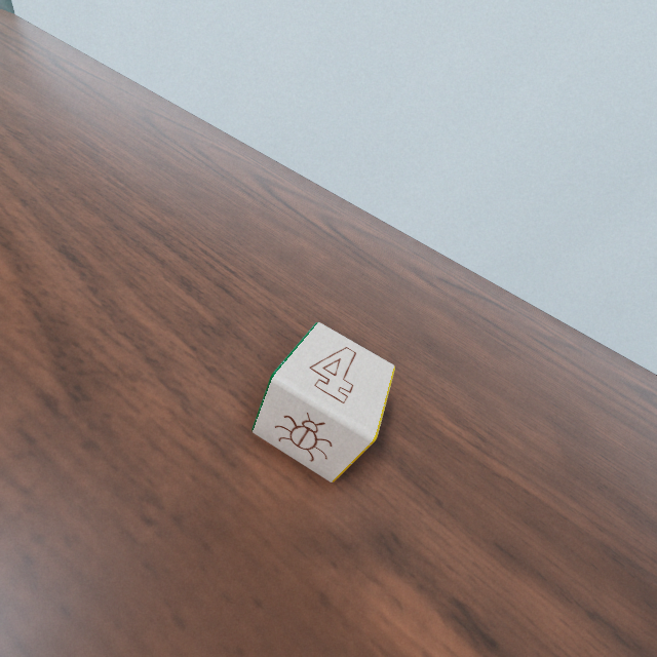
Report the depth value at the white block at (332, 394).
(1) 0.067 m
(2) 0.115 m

(1) 0.067 m

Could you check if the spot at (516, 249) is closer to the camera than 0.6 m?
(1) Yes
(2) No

(1) Yes

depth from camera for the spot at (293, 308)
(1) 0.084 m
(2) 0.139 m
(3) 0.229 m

(2) 0.139 m

